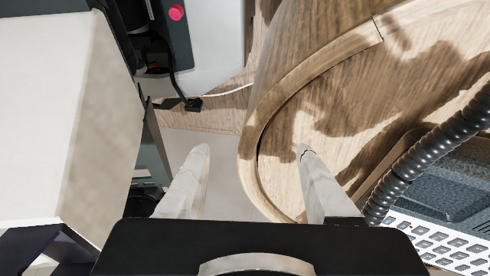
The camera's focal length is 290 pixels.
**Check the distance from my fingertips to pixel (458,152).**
13.5cm

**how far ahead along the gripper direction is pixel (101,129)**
12.3cm

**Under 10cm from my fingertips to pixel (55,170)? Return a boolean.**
false

